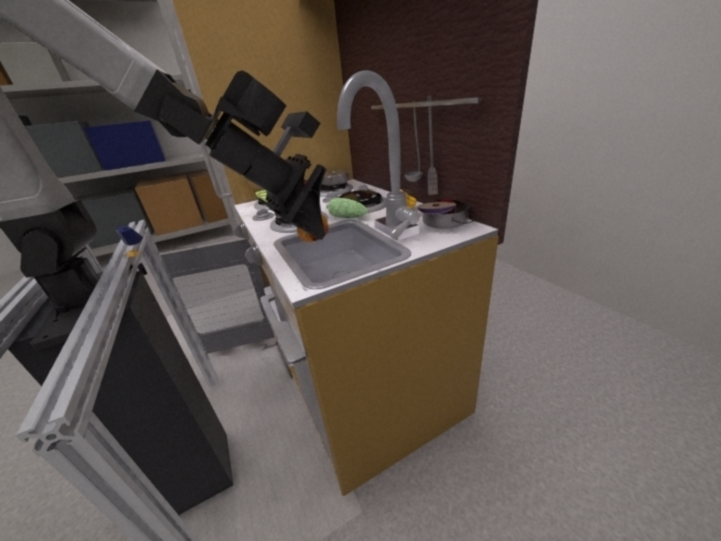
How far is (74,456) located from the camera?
10.44 inches

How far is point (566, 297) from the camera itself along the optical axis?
3.776ft

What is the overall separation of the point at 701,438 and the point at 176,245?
2499 mm

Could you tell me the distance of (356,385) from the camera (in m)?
0.518

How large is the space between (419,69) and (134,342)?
0.691 m

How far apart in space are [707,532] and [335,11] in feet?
4.432

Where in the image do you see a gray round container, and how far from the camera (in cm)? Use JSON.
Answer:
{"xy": [456, 218], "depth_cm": 54.4}

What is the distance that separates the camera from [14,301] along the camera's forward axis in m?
0.419

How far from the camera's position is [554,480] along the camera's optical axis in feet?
2.066

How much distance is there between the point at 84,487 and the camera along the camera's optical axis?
27.3 centimetres

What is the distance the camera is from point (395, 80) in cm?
65.8

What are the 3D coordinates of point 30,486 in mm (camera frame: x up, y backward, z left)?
(-520, -728, 796)

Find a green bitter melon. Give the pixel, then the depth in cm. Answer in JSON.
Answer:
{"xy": [339, 206], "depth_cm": 64.2}

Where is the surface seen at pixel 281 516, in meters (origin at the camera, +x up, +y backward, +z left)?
(-0.507, -0.623, 0.164)

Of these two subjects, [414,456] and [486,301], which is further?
[414,456]

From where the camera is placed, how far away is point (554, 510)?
1.922 ft

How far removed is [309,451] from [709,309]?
1150 millimetres

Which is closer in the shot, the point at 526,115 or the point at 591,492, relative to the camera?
the point at 591,492
